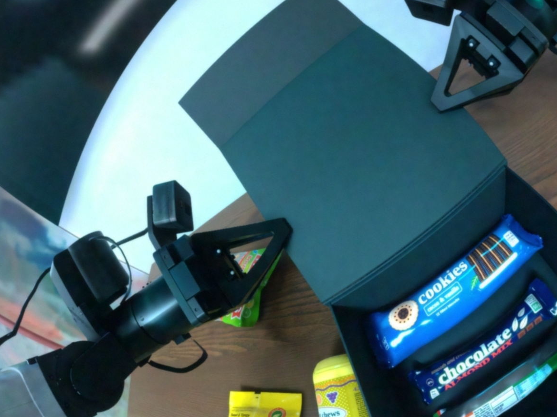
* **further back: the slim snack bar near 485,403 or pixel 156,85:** pixel 156,85
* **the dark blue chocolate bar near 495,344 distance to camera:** 12 cm
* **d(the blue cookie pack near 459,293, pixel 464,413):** 10 cm
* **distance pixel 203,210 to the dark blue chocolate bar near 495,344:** 72 cm
